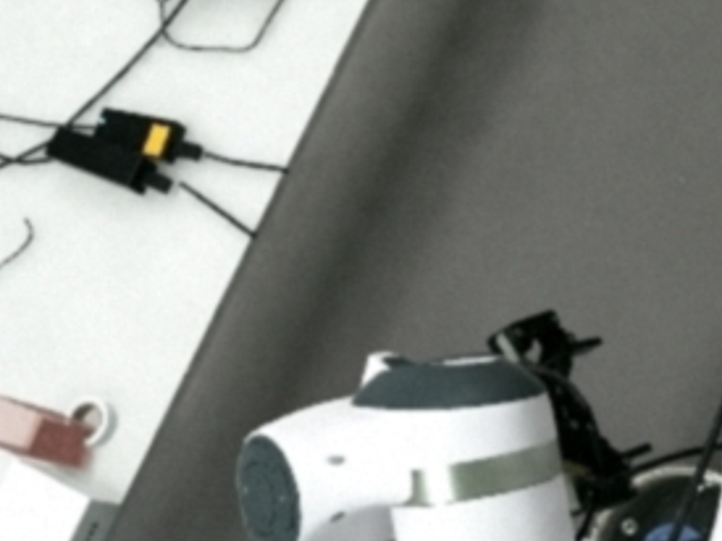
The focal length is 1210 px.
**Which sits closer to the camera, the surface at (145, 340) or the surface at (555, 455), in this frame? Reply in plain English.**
the surface at (555, 455)

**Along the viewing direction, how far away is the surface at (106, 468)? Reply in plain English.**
That's 143 centimeters.

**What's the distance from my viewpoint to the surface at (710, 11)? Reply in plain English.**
The camera is 129 centimeters from the surface at (710, 11).

